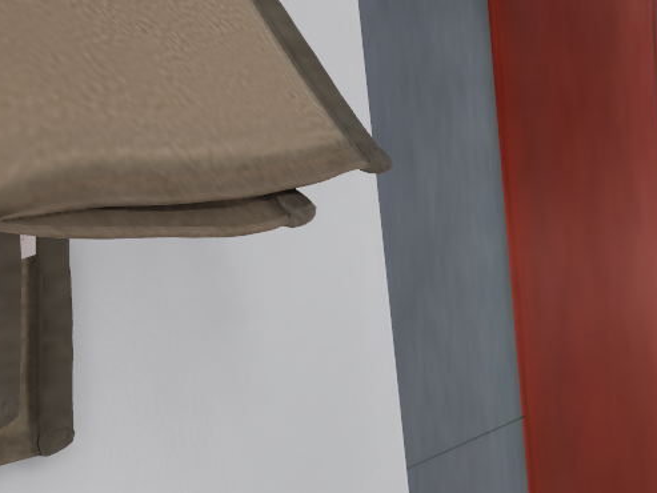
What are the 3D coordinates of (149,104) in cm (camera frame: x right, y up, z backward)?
(-4.1, 3.2, -27.1)

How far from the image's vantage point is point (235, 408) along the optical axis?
18.66 inches

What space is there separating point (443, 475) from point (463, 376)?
17.9 centimetres

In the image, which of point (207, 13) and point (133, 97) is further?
point (207, 13)

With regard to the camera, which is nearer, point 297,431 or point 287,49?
point 287,49

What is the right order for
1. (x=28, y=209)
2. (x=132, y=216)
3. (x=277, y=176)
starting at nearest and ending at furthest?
(x=28, y=209), (x=132, y=216), (x=277, y=176)

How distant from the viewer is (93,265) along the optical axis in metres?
0.418

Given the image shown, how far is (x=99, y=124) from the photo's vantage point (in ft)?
0.835

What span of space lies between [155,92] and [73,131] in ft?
0.108

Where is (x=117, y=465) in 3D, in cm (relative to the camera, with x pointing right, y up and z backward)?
(-7.5, -7.8, -42.6)

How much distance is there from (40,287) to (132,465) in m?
0.080

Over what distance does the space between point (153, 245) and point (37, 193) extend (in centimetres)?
20.8

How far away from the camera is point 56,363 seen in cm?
39.7

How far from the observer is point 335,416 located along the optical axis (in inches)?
20.64

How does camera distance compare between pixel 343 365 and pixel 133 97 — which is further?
pixel 343 365

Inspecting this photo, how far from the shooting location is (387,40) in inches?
77.01

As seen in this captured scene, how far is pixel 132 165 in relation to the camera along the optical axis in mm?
256

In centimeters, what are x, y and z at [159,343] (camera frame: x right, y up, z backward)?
(-6.3, -3.6, -44.2)

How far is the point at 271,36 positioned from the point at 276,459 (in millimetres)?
217

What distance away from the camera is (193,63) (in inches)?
11.61

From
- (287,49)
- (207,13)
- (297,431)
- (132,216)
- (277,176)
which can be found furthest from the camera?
(297,431)

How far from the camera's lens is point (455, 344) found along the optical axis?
2099 millimetres

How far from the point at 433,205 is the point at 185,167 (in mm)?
1801
